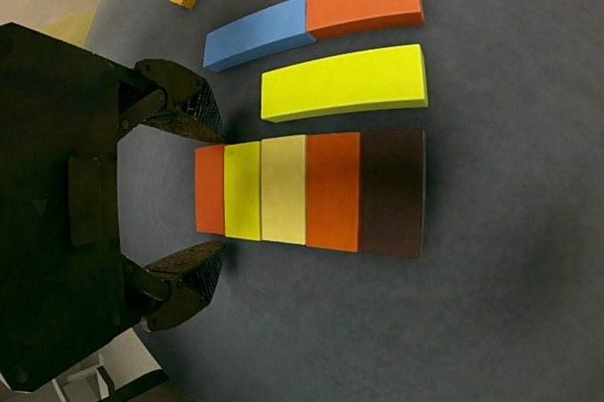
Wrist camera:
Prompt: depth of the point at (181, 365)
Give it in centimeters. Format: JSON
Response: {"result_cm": 25.9}

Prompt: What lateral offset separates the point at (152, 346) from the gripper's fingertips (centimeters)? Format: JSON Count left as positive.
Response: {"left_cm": 13.2}

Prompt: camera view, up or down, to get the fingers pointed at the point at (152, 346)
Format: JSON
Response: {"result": "down"}

